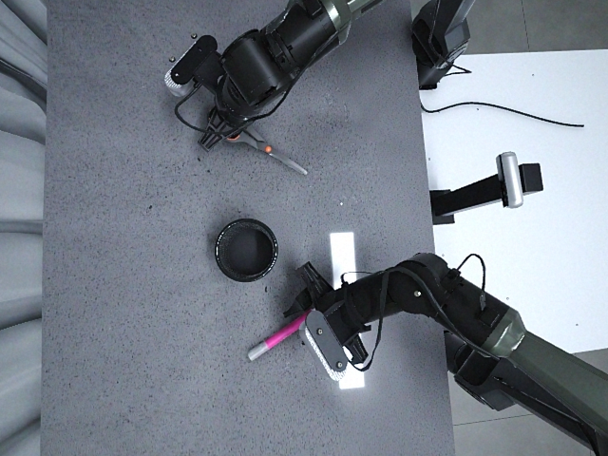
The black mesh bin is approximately 8.8 cm in width.
